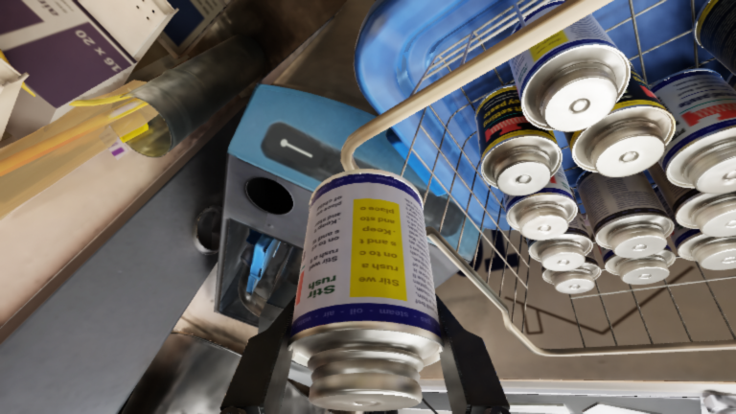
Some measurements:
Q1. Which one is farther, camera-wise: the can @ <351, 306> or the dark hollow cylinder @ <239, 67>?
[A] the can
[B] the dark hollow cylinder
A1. B

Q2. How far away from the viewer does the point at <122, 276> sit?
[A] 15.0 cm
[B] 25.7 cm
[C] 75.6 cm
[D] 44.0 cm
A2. C

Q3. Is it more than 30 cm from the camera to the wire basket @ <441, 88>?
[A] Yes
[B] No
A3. B

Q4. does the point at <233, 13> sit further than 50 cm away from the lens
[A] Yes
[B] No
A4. A

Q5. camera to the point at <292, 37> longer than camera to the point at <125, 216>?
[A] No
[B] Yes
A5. B

